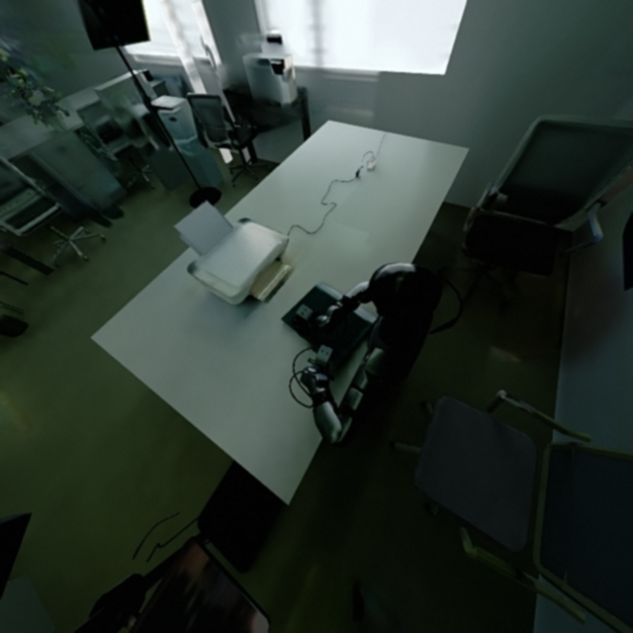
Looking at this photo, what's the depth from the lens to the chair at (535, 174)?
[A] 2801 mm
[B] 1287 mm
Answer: B
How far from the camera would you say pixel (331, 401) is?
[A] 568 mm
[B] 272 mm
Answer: A
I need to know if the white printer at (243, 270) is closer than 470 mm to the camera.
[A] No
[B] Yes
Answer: A
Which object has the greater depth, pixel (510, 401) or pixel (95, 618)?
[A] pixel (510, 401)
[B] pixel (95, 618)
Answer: A
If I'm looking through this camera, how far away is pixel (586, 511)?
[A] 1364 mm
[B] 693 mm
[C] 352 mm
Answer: B
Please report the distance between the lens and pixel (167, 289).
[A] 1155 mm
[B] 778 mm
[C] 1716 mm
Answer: A
